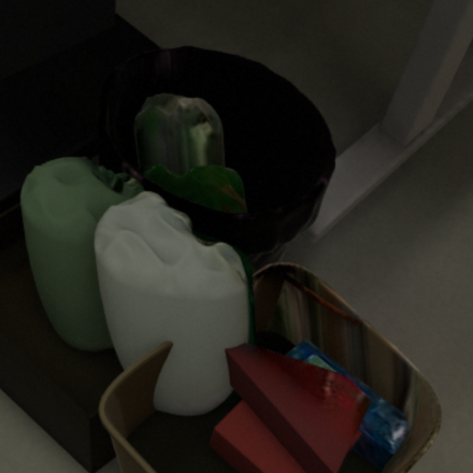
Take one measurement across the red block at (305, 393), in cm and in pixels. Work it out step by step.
Real size ≈ 8.7 cm
Endpoints: (266, 427), (332, 370)
Apparent size = √((332 - 266)² + (427 - 370)²) = 87 px
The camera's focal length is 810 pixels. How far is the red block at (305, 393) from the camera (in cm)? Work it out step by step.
Distance = focal length · real size / apparent size = 810 · 8.7 / 87 = 81.0 cm
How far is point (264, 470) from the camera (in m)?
0.788
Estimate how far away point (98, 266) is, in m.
0.754
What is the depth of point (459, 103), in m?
1.318
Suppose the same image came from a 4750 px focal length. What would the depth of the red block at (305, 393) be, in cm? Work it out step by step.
Distance = focal length · real size / apparent size = 4750 · 8.7 / 87 = 475.0 cm
